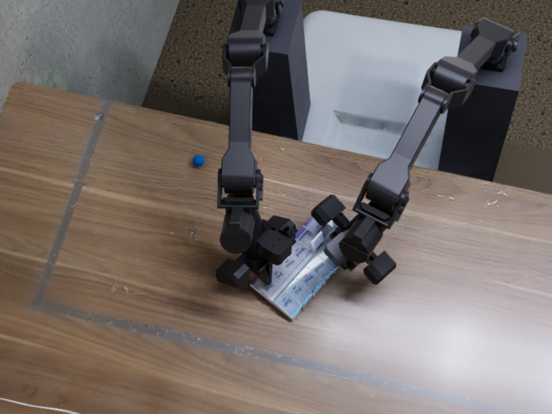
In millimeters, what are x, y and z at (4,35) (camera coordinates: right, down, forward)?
(-573, -362, 2248)

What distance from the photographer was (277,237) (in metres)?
1.99

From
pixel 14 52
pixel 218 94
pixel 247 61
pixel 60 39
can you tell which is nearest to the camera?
pixel 247 61

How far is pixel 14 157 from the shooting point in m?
2.27

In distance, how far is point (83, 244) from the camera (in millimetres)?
2185

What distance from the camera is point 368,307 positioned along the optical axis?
2.09 metres

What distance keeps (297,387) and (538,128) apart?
1447 mm

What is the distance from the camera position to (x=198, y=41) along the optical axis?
3342 mm

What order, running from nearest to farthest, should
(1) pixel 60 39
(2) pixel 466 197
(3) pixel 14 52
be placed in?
(2) pixel 466 197 < (3) pixel 14 52 < (1) pixel 60 39

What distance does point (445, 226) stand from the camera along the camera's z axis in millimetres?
2143

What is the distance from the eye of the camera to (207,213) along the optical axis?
219.1cm

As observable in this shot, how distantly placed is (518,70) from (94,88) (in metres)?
1.15

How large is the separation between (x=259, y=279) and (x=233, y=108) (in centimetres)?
36.8

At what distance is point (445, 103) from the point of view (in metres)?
1.88

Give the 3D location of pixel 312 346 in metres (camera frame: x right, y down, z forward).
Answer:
(0.071, 0.270, 2.070)

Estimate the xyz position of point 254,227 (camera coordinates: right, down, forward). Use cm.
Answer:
(-3.9, 3.8, 198.3)

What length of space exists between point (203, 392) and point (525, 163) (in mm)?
1450

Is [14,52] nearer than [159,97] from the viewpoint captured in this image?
Yes

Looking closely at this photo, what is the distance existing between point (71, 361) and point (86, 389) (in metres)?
0.06

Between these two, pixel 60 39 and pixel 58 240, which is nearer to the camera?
pixel 58 240

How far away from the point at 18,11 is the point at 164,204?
53.0 cm

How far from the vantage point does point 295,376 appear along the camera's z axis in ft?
6.73

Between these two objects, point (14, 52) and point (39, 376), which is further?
point (14, 52)
